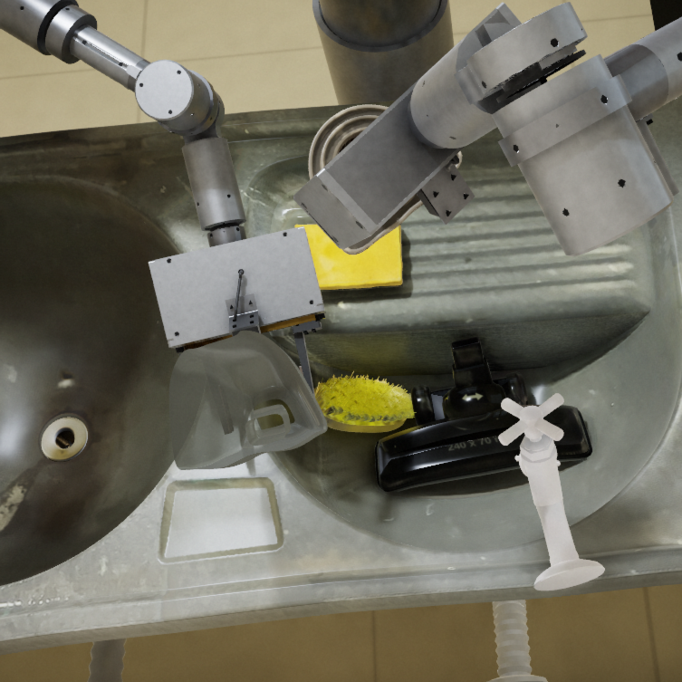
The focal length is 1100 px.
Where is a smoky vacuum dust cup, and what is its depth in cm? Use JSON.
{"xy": [212, 427], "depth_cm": 96.8}
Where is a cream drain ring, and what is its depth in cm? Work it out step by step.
Pixel: (74, 434)
Endpoints: (41, 439), (87, 439)
Size in the image = 87 - 41 = 46 px
Real size ≈ 5.8 cm
Distance from the camera = focal length * real size / size in the image = 1100 * 5.8 / 46 = 138.7 cm
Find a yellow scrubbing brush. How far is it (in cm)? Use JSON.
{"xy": [369, 414], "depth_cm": 123.4}
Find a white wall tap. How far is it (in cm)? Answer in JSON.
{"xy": [560, 541], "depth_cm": 82.6}
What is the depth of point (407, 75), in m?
1.268
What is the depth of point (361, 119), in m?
0.758
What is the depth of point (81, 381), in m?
1.358
